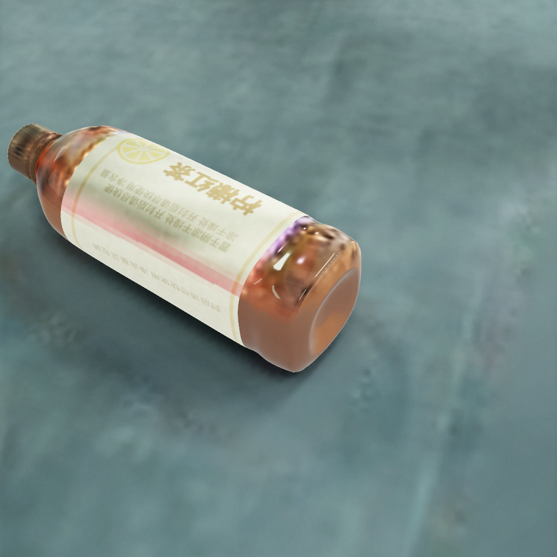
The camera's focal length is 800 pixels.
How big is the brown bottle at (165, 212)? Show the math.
Physical span ≈ 16.7 cm
Endpoints: (48, 143), (346, 321)
Span in pixels = √((346 − 48)² + (321 − 143)²) = 347 px
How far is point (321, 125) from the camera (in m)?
0.47
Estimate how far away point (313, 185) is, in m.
0.44
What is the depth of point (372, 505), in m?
0.33
